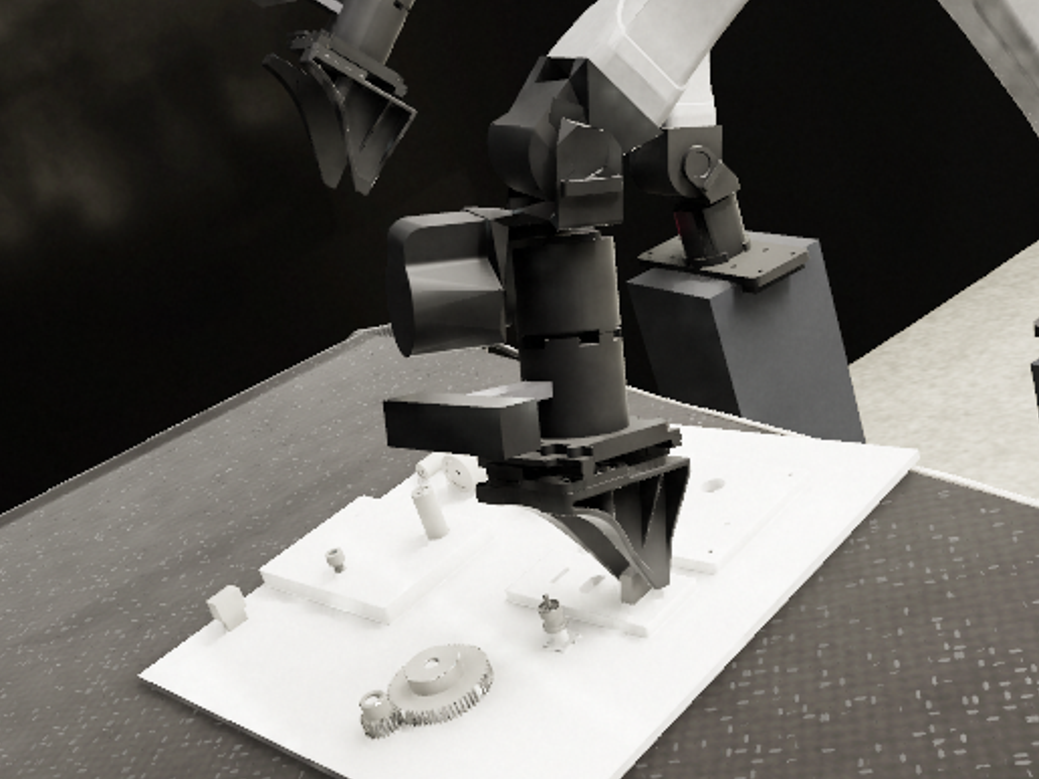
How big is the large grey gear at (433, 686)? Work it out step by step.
Real span ≈ 5.8 cm
Endpoints: (395, 706), (487, 660)
Apparent span = √((487 − 395)² + (706 − 660)²) = 103 px
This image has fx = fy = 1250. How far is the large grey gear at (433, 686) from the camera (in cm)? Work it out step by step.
Depth = focal length × real span ÷ apparent span = 1250 × 5.8 ÷ 103 = 70.4 cm
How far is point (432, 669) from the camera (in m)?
0.710
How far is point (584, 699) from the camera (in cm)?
67.4
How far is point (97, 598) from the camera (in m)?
1.010
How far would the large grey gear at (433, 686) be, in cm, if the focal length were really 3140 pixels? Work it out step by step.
Depth = focal length × real span ÷ apparent span = 3140 × 5.8 ÷ 103 = 176.8 cm
